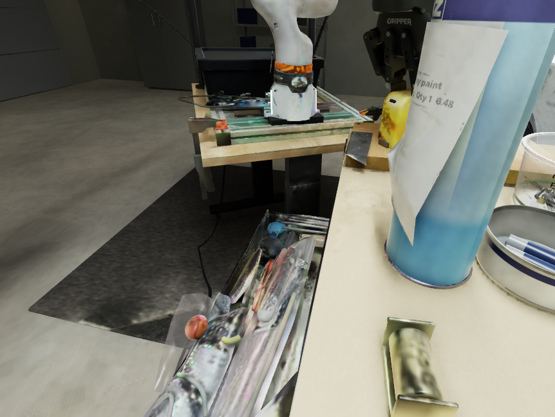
If I'm looking through this camera, how far away is the tall spray can seen at column 458, row 93, in m? No need to be exact.
Answer:
~0.14 m
How far is the small metal roll seen at column 407, row 349 from me, looking through this camera, in m? No need to be exact.
Answer:
~0.15 m
what is distance of the point at column 424, row 267 to the camera
Measure in m. No need to be exact.
Answer:
~0.21 m
What's the distance to the point at column 26, row 327 from the camera position, in m? No need to be exact.
Answer:
~1.32 m
Guess how far the point at column 469, row 19 is from the lens. Measure in m. No need to be exact.
Answer:
~0.13 m
The small metal roll seen at column 407, row 349 to the tall spray can seen at column 458, row 93, how far, in m? No need to be exact.
Answer:
~0.13 m
At what distance from the camera does the point at column 339, row 365 appear, in m? No need to be exact.
Answer:
~0.18 m
